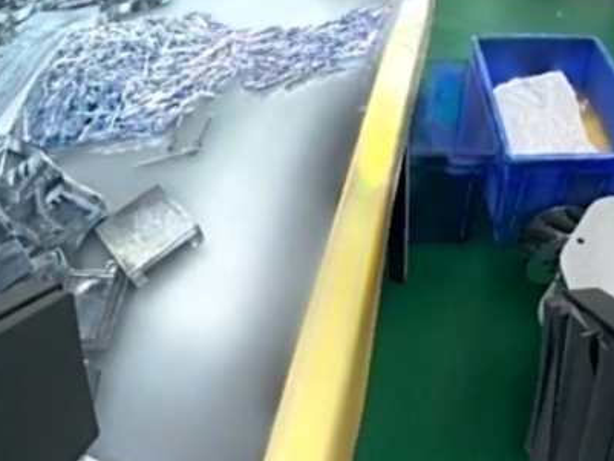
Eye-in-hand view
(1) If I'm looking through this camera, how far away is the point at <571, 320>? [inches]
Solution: around 2.2 in
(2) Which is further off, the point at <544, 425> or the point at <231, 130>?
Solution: the point at <231, 130>
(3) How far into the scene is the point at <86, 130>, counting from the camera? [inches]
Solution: around 12.3 in
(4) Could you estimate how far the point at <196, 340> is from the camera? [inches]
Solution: around 8.2 in
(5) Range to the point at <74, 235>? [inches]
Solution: around 9.6 in
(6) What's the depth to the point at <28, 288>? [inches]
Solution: around 2.8 in
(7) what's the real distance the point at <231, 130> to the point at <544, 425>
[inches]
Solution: around 10.4 in
